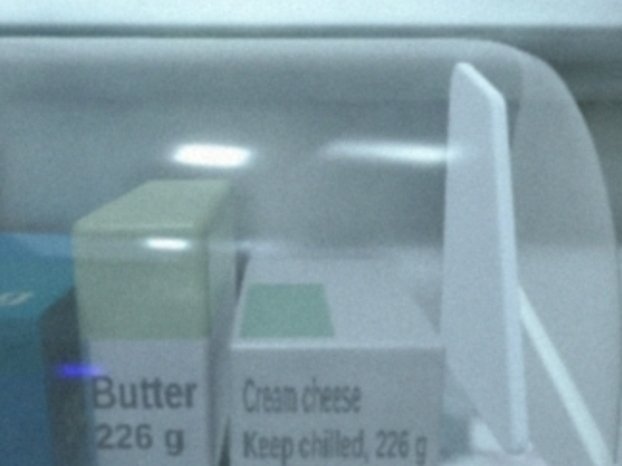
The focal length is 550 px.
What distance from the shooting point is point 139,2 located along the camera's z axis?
0.540 ft

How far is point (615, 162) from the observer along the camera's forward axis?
23.3 cm

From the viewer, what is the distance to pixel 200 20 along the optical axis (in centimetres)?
16.7

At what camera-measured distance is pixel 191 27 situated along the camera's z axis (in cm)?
16.8
